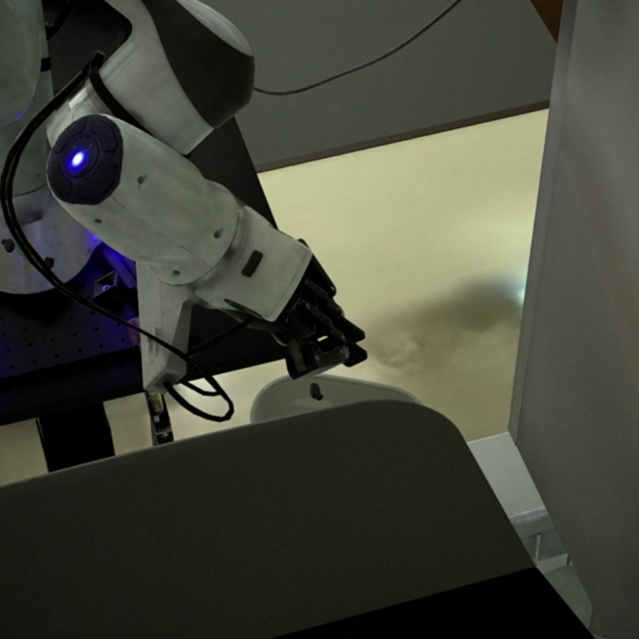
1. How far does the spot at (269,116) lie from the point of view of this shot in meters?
3.30 metres.
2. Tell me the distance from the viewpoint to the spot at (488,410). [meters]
2.81 metres.
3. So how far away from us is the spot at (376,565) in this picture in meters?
0.81 metres.
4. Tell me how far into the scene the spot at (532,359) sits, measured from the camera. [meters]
1.07 metres.
